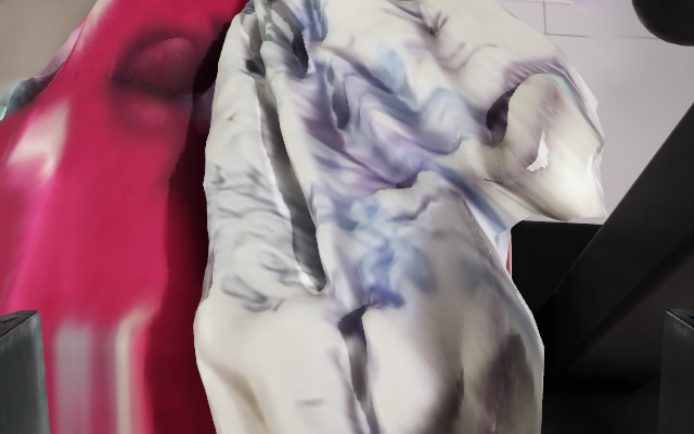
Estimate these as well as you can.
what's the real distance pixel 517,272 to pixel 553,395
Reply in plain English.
roughly 0.247 m
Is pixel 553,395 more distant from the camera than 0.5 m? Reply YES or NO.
YES.
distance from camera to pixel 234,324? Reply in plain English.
Estimated at 0.137 m.
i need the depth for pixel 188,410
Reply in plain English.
It's about 0.172 m away.
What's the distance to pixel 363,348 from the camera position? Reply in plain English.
About 0.137 m.
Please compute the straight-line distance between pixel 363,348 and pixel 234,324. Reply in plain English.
0.026 m or so.
